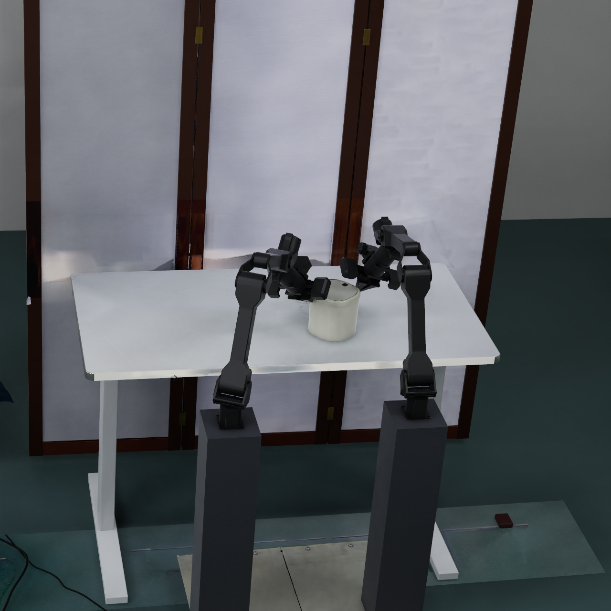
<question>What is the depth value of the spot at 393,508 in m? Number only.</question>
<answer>4.19</answer>
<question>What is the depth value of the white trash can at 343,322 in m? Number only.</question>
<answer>4.42</answer>
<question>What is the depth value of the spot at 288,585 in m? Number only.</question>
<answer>4.54</answer>
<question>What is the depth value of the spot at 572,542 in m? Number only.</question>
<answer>4.96</answer>
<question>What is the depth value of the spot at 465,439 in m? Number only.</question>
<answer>5.44</answer>
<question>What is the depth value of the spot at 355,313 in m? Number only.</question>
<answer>4.44</answer>
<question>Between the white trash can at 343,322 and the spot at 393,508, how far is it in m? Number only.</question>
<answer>0.56</answer>
